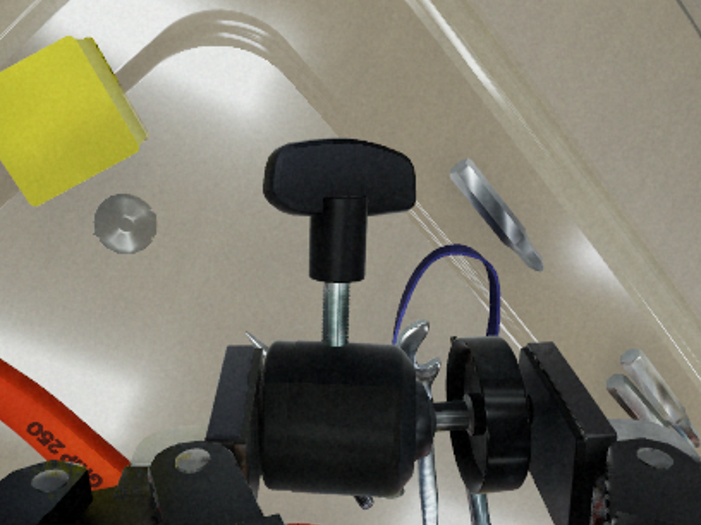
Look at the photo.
Prompt: closer one? the blue rubber band located at (493,318) / the small yellow block located at (38,100)
Return JSON.
Response: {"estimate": "small yellow block"}

Prompt: How far is the spot at (79,160) from where the picture was taken, in millimetres? Return JSON.
Response: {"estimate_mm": 160}

Prompt: From the camera, how far is the spot at (200,462), in millimetres? Return JSON.
Response: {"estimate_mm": 100}

Prompt: What's the straight distance from the blue rubber band located at (493,318) over to the small yellow block located at (38,100), in millimetres? Return JSON.
Response: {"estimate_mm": 131}

